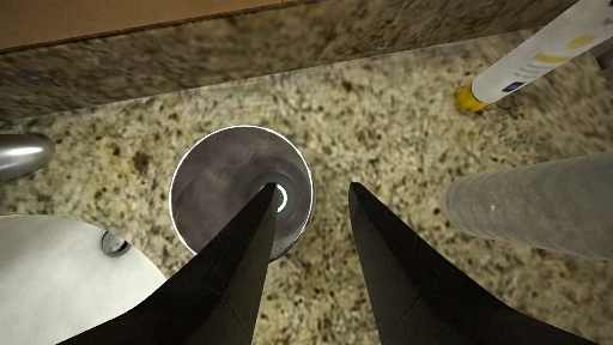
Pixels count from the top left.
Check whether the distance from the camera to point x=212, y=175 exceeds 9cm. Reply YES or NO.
YES
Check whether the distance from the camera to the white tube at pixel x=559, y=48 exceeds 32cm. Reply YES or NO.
NO
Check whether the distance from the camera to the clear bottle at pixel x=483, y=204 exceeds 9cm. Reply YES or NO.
YES
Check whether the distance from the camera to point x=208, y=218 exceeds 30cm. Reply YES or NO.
NO
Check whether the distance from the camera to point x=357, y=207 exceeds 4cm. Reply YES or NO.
YES
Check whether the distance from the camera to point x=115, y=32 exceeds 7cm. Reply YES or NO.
YES
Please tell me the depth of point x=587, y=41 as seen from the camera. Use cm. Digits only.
13.8
